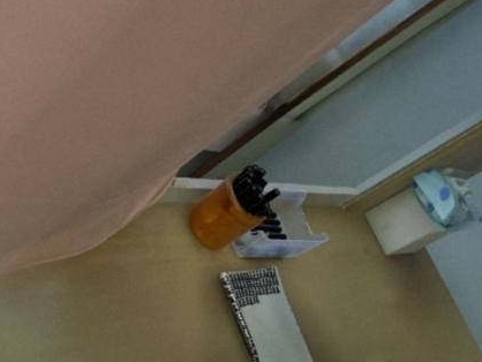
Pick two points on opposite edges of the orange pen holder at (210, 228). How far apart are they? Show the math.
Real span ~ 9.1 cm
Edge pixels: (208, 192), (239, 237)
Span in the image = sqrt((239 - 208)**2 + (237 - 192)**2) = 55 px
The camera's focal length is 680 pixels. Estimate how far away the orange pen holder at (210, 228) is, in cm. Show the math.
Distance = focal length * real span / span in the image = 680 * 9.1 / 55 = 112.5 cm
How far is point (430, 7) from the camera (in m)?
1.888
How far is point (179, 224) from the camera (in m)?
1.166
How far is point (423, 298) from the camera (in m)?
1.634
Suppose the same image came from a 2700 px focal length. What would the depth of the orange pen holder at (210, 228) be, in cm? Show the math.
Distance = focal length * real span / span in the image = 2700 * 9.1 / 55 = 446.7 cm
